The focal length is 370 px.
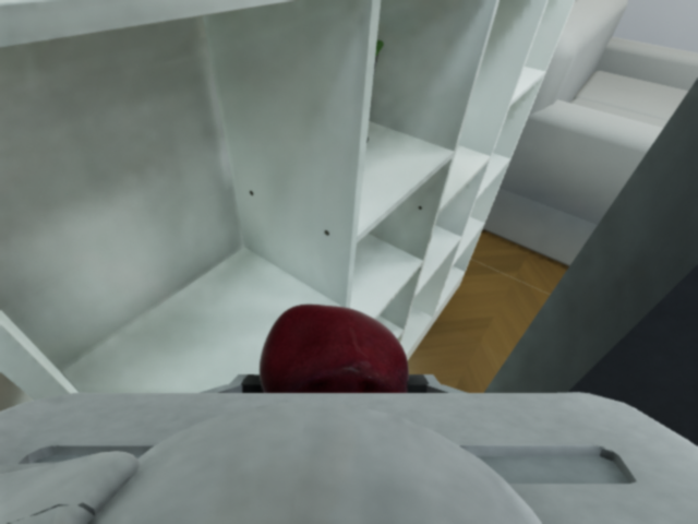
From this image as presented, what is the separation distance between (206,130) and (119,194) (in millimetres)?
119

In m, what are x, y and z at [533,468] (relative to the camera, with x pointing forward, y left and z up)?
(0.088, -0.044, -0.049)

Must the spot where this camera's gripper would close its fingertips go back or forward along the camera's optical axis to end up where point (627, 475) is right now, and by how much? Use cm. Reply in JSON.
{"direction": "back", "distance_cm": 9.7}

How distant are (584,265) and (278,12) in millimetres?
324

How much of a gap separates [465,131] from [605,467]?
33.41 inches

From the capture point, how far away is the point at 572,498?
0.073 m

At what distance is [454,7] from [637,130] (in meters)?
1.128

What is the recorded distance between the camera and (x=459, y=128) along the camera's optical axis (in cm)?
55.3

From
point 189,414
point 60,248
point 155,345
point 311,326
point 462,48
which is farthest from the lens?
point 462,48

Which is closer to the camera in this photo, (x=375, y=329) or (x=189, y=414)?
(x=189, y=414)

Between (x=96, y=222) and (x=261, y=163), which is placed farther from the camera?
(x=261, y=163)

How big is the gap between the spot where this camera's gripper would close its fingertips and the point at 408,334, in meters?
1.046

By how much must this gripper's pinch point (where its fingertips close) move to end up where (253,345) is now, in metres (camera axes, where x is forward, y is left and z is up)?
(0.261, 0.109, -0.038)

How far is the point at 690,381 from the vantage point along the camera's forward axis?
19.0cm

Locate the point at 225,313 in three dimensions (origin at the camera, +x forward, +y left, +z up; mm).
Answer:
(473, 160, -67)

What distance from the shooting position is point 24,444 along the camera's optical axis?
93 mm

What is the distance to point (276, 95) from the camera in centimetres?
35.6

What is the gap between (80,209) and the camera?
34.6 centimetres

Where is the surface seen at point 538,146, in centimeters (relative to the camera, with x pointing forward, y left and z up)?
(139.5, -72.0, 43.8)

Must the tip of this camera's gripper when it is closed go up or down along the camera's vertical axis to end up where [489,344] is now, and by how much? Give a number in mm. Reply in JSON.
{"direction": "down", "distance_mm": 228}

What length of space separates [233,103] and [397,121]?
30.0 centimetres

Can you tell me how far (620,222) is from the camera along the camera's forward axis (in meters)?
0.255

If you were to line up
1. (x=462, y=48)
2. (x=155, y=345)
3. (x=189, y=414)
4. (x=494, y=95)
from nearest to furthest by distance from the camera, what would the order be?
(x=189, y=414) < (x=155, y=345) < (x=462, y=48) < (x=494, y=95)

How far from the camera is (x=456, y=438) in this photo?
0.097 metres

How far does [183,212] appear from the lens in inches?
17.60

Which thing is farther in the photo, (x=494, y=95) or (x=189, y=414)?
(x=494, y=95)
